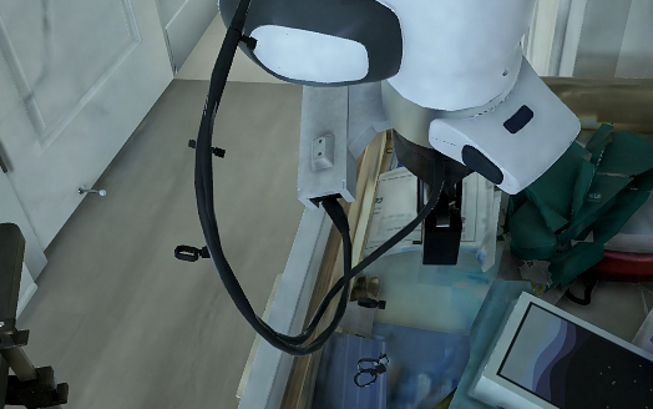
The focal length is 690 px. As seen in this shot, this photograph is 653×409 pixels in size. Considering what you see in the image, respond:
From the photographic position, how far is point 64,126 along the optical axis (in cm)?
181.2

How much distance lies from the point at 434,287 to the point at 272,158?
56.71 inches

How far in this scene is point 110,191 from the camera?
6.572 ft

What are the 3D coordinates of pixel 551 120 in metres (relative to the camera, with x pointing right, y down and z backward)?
(0.140, -0.053, -0.442)

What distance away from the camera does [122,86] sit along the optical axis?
6.793ft

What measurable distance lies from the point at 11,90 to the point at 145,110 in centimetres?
64.7

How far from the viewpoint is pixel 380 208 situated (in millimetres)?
716

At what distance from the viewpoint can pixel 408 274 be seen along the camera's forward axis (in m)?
0.677

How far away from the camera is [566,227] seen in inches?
26.72

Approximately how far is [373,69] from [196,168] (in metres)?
0.129

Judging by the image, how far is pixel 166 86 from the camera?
2344 mm

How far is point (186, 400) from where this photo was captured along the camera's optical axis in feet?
4.777

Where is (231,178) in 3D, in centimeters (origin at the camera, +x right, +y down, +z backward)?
(-27.8, -7.4, -200.6)

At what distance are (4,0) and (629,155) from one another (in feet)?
4.552

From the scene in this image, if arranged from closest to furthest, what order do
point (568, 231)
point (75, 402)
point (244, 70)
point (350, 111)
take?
point (350, 111) < point (568, 231) < point (75, 402) < point (244, 70)

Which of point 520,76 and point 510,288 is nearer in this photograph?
point 520,76

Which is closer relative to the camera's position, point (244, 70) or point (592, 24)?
point (592, 24)
